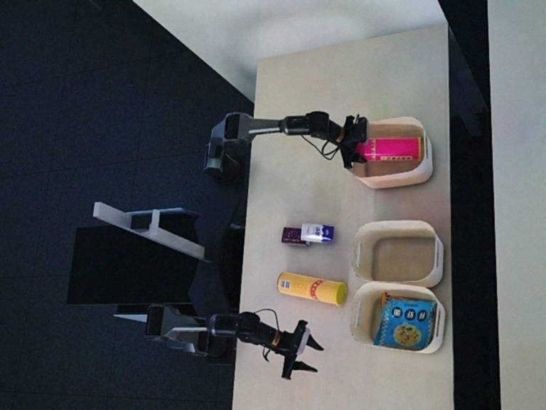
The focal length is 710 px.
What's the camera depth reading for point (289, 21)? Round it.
Point (289, 21) sits about 234 centimeters away.
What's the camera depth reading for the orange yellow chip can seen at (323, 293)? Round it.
The orange yellow chip can seen at (323, 293) sits about 214 centimeters away.
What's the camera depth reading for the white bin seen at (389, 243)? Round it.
The white bin seen at (389, 243) sits about 216 centimeters away.
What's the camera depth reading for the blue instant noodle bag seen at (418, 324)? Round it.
The blue instant noodle bag seen at (418, 324) sits about 196 centimeters away.
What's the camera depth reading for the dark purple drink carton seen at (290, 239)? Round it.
The dark purple drink carton seen at (290, 239) sits about 229 centimeters away.
